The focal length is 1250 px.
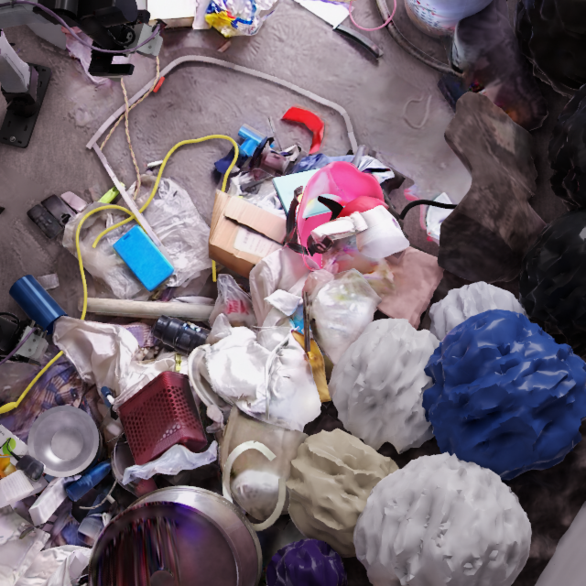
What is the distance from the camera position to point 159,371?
263.7cm

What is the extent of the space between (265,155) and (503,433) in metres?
0.83

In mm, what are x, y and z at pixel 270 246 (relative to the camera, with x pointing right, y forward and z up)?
(-47, 2643, 98)

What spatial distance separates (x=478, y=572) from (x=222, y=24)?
138.7 cm

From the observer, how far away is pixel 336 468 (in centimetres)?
239.2

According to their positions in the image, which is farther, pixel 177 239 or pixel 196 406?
pixel 177 239

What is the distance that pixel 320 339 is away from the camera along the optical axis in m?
2.53

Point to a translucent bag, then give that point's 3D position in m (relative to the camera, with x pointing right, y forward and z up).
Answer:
(330, 314), at (0.077, 2.538, -0.044)

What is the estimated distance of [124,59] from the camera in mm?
2848

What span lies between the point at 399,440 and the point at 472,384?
20.2cm

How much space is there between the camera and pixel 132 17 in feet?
7.72

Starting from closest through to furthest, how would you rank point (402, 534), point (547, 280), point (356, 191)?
point (402, 534), point (547, 280), point (356, 191)

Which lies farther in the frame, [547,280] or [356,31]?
[356,31]

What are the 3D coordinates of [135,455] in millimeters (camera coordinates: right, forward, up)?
(-319, 2526, -329)

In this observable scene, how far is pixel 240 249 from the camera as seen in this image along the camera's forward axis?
8.633 ft

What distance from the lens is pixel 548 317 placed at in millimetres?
2523

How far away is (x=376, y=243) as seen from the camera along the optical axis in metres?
2.52

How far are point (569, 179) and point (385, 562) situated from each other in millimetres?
878
